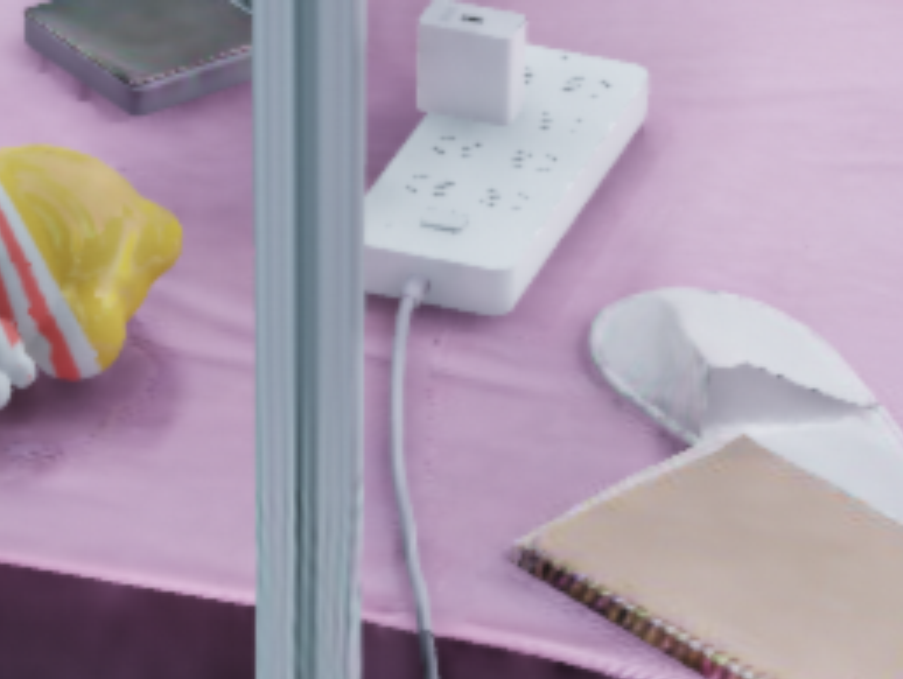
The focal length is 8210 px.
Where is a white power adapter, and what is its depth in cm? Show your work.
Location: (470, 75)
Edges: (416, 63), (525, 63)
Apparent span = 525 - 416 = 109 px
Actual span ~ 5.5 cm
Distance = focal length * actual span / apparent span = 8210 * 5.5 / 109 = 414.3 cm
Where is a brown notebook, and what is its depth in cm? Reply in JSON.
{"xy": [747, 544], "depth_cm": 380.9}
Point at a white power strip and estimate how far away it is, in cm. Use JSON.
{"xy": [540, 173], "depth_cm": 407.2}
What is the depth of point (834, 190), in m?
4.12
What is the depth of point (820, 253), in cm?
406.7
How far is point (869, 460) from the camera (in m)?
3.89
